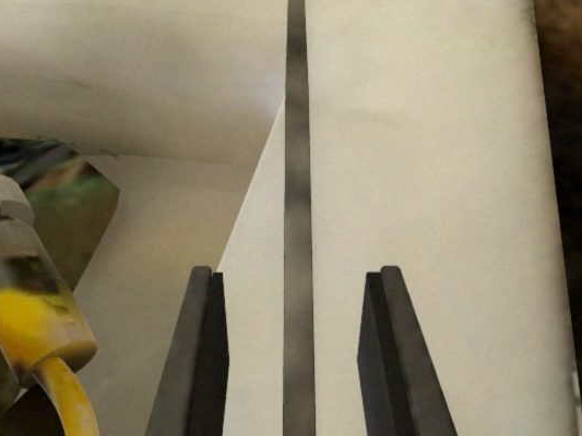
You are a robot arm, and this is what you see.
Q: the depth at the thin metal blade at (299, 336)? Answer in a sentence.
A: It's roughly 15.0 cm from the lens.
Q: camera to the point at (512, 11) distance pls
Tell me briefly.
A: Roughly 22.2 cm from the viewpoint.
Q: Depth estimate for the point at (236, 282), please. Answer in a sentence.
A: The depth is 16.2 cm.
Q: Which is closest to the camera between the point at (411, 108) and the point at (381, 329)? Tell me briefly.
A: the point at (381, 329)
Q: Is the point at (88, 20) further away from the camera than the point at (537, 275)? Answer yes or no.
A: Yes.
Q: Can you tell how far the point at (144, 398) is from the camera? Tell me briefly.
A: 22.4 cm or so.
